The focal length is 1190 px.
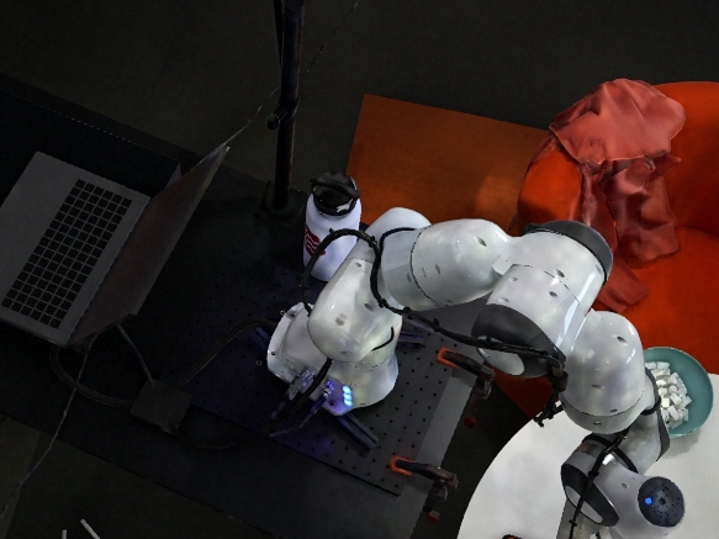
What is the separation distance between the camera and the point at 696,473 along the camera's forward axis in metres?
2.13

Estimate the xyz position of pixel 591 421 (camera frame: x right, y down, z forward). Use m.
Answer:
(0.295, 0.193, 1.513)

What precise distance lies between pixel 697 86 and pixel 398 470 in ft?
3.58

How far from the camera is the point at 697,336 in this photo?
259.7cm

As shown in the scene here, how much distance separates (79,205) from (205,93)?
4.275 feet

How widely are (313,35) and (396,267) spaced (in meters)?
2.00

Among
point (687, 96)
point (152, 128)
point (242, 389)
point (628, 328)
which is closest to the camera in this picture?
point (628, 328)

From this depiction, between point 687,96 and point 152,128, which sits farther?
point 152,128

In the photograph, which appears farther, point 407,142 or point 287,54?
point 407,142

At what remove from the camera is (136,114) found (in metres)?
3.26

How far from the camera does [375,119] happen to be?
3316 millimetres

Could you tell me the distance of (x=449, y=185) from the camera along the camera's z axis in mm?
3238

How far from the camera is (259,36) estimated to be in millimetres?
3413

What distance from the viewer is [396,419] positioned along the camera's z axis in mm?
2030

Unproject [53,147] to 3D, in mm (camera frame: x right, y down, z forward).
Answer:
(-549, -219, 2132)

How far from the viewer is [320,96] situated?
333.6 centimetres

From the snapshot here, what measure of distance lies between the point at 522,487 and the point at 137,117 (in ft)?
5.48
